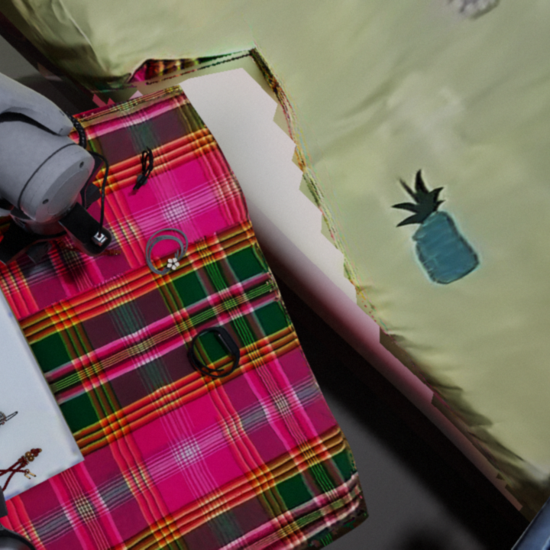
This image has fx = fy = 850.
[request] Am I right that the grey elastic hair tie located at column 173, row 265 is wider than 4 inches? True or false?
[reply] false
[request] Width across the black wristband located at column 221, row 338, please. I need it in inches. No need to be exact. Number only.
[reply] 2
